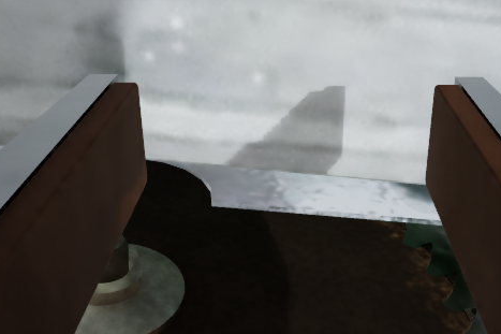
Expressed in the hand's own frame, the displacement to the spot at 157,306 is 4.4 cm to the left, 9.6 cm down and 8.3 cm forward.
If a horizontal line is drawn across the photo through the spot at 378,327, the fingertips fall above it.
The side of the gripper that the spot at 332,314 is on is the right.
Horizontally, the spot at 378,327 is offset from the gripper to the right.
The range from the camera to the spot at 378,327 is 21.0 cm.
